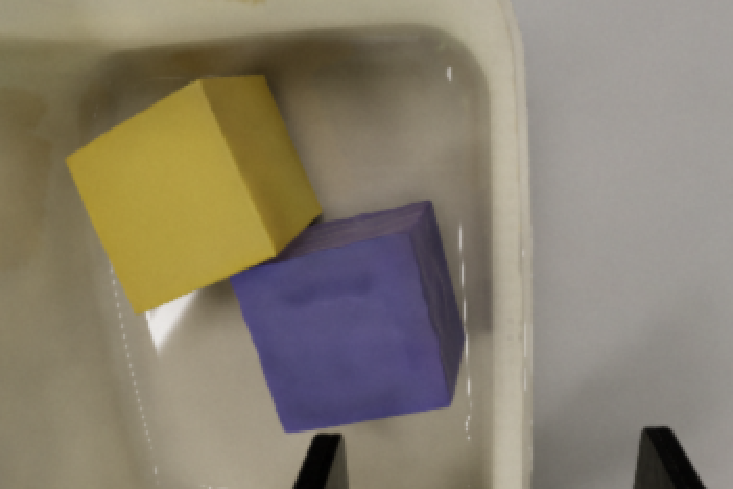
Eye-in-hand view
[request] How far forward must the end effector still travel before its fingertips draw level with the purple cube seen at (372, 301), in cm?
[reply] 5.5 centimetres
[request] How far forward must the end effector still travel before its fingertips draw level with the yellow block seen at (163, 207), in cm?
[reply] 5.6 centimetres
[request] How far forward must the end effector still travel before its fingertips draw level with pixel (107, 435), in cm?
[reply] 9.5 centimetres
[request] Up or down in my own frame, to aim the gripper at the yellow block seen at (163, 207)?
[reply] up
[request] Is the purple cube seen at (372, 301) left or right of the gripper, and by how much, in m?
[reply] left: 0.035 metres
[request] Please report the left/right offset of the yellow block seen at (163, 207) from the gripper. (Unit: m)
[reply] left: 0.103 metres
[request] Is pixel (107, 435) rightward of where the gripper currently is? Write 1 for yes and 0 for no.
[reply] 0
